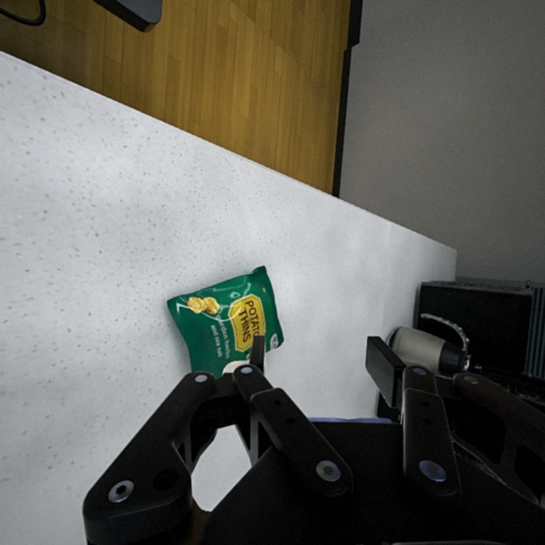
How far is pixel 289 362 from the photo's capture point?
1.617ft

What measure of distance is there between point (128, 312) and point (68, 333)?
0.052 m

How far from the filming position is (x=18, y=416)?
0.748 ft

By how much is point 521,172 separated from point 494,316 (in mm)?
1017

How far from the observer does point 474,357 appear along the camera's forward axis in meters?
0.885

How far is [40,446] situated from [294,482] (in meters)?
0.291

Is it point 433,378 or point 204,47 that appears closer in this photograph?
point 433,378

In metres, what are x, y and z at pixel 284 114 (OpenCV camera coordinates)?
(0.072, -0.974, 1.668)

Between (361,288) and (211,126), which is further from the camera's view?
(211,126)

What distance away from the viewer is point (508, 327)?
32.65 inches

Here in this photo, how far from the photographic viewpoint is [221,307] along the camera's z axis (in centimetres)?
33.3

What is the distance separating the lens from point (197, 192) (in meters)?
0.332

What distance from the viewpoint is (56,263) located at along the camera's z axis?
9.38 inches

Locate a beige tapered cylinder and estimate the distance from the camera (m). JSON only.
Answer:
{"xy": [411, 346], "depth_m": 0.814}

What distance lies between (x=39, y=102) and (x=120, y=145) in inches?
2.47

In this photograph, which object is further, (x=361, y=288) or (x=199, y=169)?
(x=361, y=288)

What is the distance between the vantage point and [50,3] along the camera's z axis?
33.78 inches

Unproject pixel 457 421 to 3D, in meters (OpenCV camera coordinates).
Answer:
(0.075, 0.060, 0.109)
